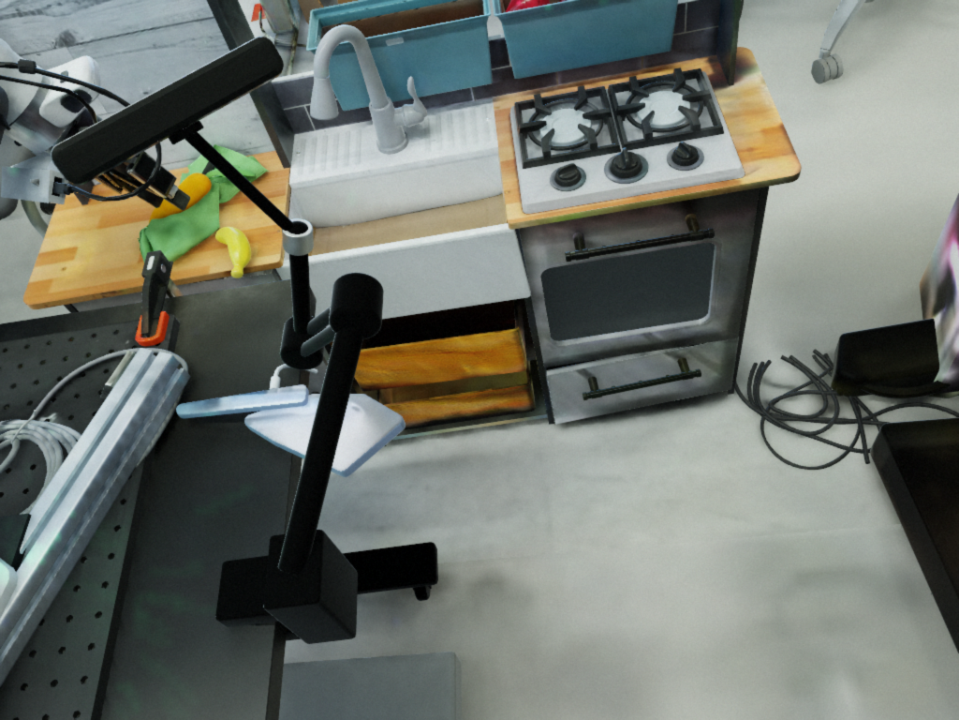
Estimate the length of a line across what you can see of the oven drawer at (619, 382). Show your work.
Actual span ≈ 33.3 cm
Opposite edges: (550, 395), (734, 362)
Span in pixels = √((734 − 550)² + (395 − 362)²) = 187 px
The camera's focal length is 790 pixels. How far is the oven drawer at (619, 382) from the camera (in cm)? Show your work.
Distance = focal length × actual span ÷ span in pixels = 790 × 33.3 ÷ 187 = 140.7 cm
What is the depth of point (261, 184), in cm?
121.4
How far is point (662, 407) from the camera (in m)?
1.52
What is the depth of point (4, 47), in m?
0.87
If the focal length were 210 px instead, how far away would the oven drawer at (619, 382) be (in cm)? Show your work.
Distance = focal length × actual span ÷ span in pixels = 210 × 33.3 ÷ 187 = 37.4 cm
